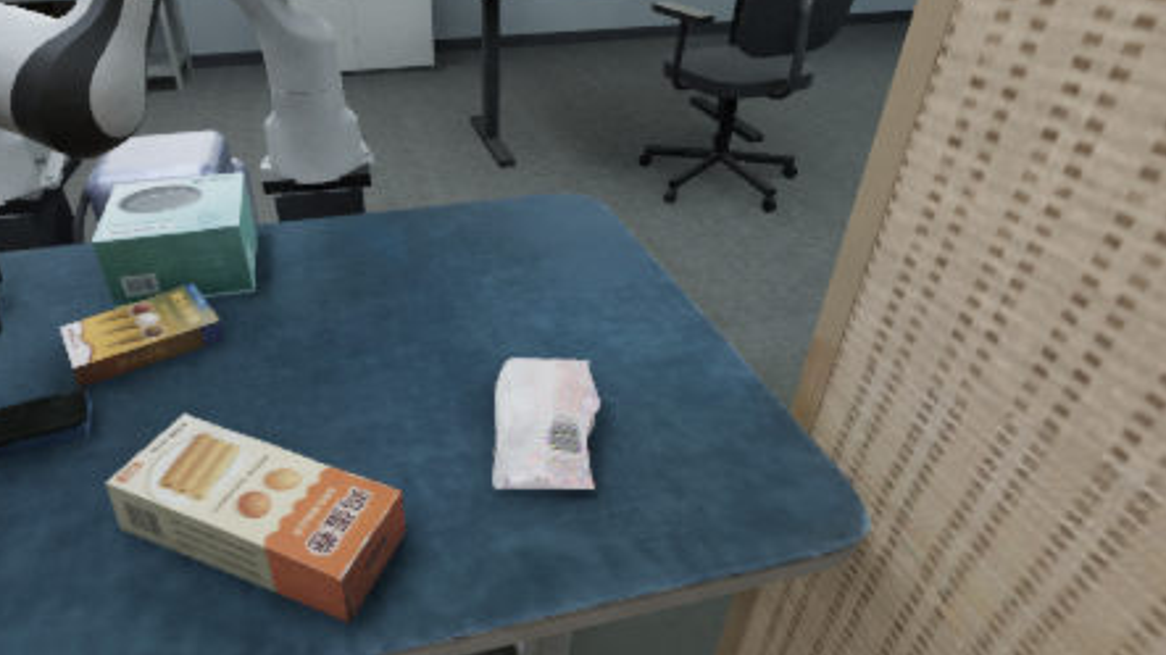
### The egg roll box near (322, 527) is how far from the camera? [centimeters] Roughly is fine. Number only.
52

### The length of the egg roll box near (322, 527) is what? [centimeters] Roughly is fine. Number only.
23

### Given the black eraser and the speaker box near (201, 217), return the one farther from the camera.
speaker box

